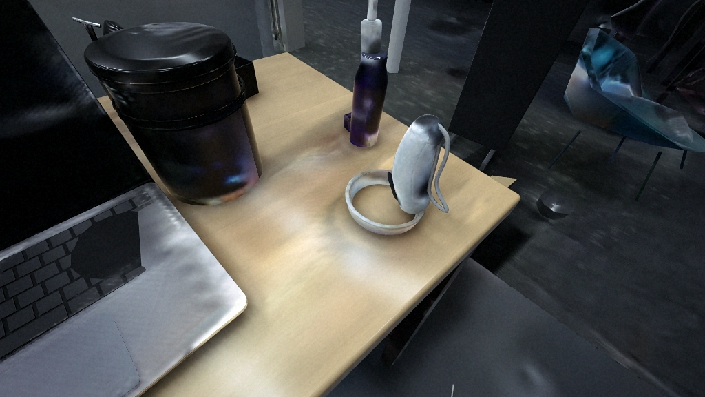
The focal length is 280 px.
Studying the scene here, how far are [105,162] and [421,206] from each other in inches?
14.36

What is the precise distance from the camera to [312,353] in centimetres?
24.2

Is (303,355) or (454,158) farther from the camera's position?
(454,158)

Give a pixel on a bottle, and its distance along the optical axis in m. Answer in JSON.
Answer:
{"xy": [365, 126], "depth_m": 0.410}

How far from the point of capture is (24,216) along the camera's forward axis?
283 millimetres

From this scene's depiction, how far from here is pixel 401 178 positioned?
1.007 ft

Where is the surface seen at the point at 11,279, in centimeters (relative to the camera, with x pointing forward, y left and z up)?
(25.4, 31.0, -7.3)

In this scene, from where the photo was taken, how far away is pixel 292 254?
306 mm

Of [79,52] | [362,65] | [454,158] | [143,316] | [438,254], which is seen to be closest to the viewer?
[143,316]

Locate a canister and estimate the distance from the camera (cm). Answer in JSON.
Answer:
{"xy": [193, 134], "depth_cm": 27.5}

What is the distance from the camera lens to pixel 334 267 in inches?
11.75

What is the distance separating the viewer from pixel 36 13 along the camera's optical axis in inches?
10.95

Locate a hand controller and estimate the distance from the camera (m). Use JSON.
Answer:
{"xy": [421, 152], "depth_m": 0.278}

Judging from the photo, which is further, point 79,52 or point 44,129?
point 79,52

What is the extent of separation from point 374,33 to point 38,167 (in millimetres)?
391

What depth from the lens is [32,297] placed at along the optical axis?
244 millimetres

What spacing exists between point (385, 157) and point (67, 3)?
2.134 feet

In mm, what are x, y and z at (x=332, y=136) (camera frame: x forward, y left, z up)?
(457, 32, 102)

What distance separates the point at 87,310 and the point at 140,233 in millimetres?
80

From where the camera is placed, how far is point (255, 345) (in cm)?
24.4
